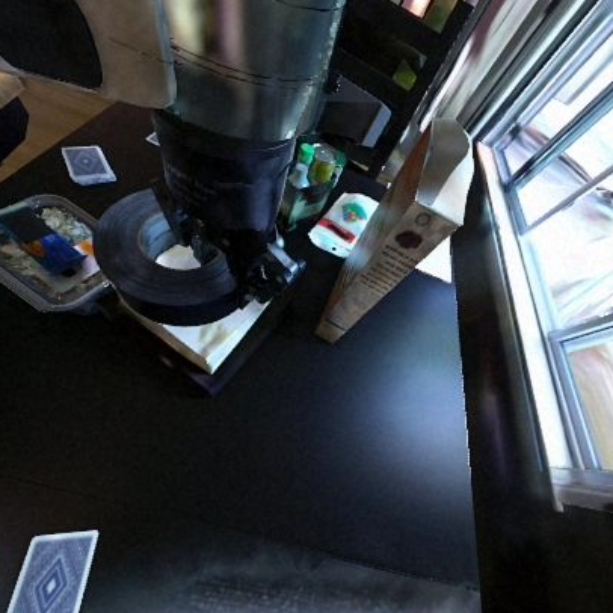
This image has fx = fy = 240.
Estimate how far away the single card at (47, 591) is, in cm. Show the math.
True span ≈ 6.9 cm
Endpoints: (16, 581), (81, 603)
Apparent span = sqrt((81 - 16)^2 + (603 - 581)^2) = 69 px
Distance from the camera = focal length * true span / apparent span = 240 * 6.9 / 69 = 24.0 cm
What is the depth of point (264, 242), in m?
0.171
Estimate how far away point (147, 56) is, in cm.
7.8
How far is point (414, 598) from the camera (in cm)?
32.6
